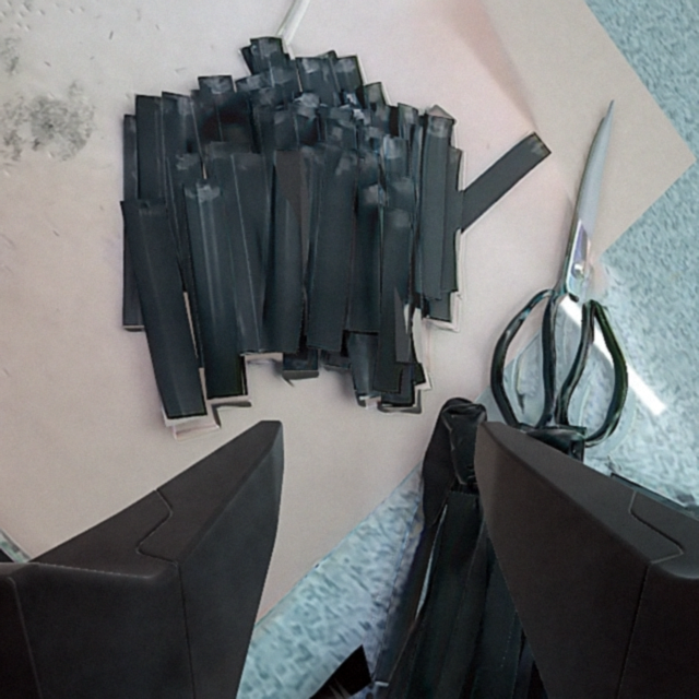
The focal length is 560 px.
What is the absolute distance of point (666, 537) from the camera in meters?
0.061

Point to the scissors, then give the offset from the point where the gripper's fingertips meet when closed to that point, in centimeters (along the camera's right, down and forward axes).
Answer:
(591,182), offset (16.9, -13.9, 29.3)

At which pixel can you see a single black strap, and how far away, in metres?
(473, 197), 0.375 metres

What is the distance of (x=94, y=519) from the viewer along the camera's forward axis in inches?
11.01

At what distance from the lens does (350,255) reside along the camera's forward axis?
32.7 cm

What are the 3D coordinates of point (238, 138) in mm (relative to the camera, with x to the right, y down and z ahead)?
(-66, -125, 329)

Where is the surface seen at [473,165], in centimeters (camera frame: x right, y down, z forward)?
(8.5, -12.7, 38.2)

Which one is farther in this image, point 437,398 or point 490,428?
point 437,398

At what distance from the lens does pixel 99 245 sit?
0.989ft

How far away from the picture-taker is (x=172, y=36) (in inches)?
13.12

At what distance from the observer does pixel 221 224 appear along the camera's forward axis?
31.1 cm

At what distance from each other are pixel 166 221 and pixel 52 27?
129mm

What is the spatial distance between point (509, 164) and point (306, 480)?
0.256m

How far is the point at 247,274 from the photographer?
12.40 inches

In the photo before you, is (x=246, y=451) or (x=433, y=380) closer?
(x=246, y=451)

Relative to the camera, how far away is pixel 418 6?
390mm

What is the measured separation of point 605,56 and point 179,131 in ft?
1.109

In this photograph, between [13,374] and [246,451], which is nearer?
[246,451]

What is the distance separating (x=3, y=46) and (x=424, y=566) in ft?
1.228
